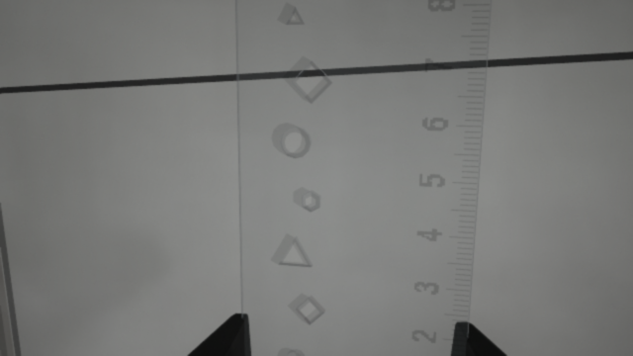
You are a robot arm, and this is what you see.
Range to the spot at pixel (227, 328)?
About 10.4 cm
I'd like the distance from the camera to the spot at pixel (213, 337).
About 9.9 cm
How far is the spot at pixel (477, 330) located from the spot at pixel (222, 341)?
About 4.9 cm
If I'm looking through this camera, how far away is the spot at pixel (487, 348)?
About 9.6 cm
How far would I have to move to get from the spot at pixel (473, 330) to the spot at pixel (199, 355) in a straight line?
About 5.2 cm
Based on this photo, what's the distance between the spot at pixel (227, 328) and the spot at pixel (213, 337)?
About 0.5 cm
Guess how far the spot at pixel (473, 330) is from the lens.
About 10.5 cm
